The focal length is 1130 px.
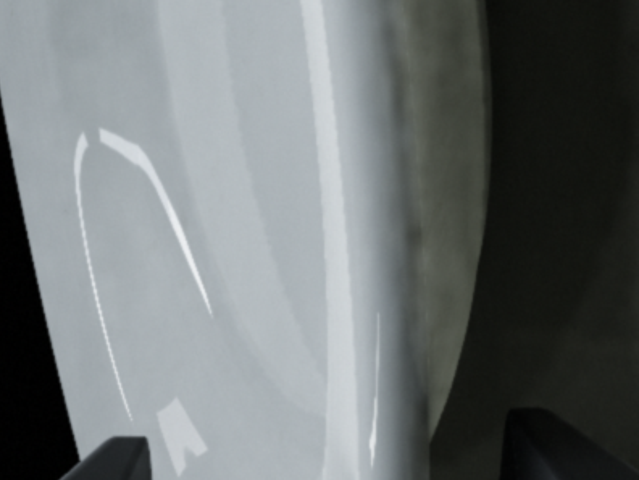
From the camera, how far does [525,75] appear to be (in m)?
0.114

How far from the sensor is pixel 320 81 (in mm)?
75

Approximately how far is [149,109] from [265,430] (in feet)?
0.238

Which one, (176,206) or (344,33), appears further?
(176,206)

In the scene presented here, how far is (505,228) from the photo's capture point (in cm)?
12.3

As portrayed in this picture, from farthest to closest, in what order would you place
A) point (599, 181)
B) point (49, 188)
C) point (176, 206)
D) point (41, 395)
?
point (41, 395) → point (49, 188) → point (176, 206) → point (599, 181)

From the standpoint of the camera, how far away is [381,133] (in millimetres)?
60

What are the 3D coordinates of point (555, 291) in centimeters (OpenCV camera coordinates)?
(2.4, 0.5, 11.6)

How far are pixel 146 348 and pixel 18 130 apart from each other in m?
0.064

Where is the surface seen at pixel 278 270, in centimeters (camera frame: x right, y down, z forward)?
(-0.6, 0.5, 17.1)

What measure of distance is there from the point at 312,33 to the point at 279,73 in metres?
0.079

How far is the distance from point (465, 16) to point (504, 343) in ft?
0.137

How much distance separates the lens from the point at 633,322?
4.10 inches

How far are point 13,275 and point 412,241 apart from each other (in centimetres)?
152.2

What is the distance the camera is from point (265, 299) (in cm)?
18.0

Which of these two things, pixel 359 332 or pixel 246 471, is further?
pixel 246 471

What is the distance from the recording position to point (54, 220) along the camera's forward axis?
9.37 inches

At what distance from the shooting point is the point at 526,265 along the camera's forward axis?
4.74 inches

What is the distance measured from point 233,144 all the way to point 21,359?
1.436 metres

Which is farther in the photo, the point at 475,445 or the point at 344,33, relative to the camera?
the point at 475,445

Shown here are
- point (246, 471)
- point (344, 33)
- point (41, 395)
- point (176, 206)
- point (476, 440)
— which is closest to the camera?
point (344, 33)

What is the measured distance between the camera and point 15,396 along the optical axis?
61.16 inches

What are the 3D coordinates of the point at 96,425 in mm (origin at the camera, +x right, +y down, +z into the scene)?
(-44, 37, 224)
